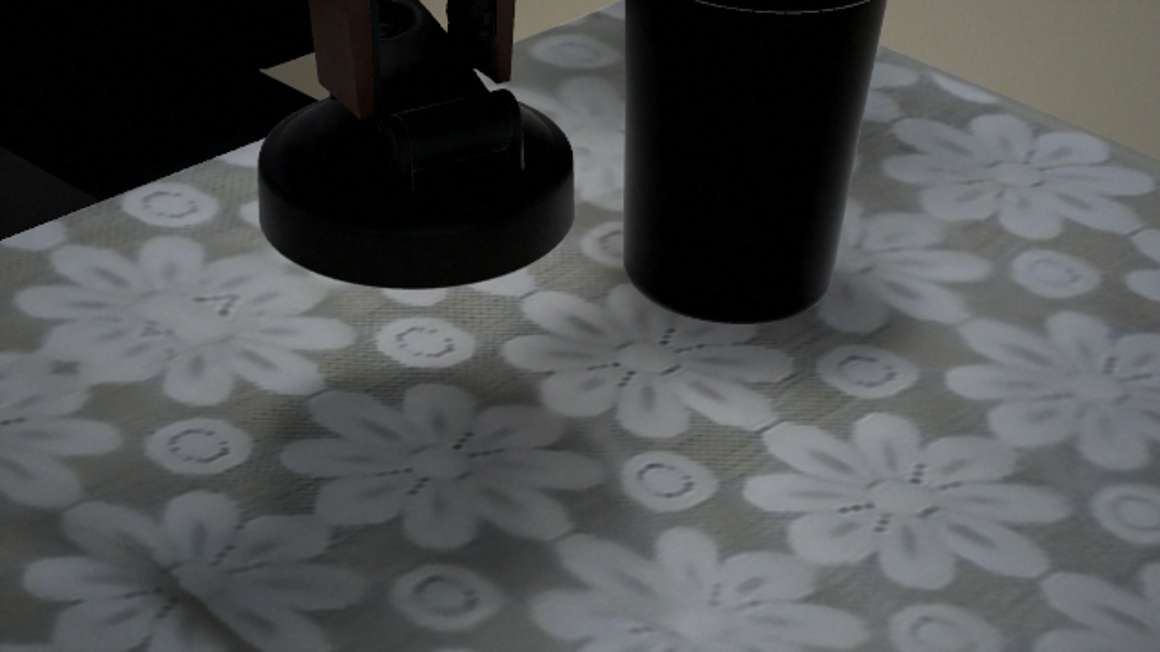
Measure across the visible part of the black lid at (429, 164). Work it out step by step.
Actual size ~ 7.1 cm
Edge pixels: (328, 278), (499, 88)
Size in pixels = sqrt((499 - 328)**2 + (278 - 88)**2) = 256 px
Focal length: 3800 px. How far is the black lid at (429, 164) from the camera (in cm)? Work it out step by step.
Depth = focal length * actual size / size in pixels = 3800 * 7.1 / 256 = 105.4 cm
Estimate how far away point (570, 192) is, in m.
1.082
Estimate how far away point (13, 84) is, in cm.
234.0
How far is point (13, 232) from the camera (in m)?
1.577
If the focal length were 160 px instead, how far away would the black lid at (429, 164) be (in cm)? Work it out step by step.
Depth = focal length * actual size / size in pixels = 160 * 7.1 / 256 = 4.4 cm
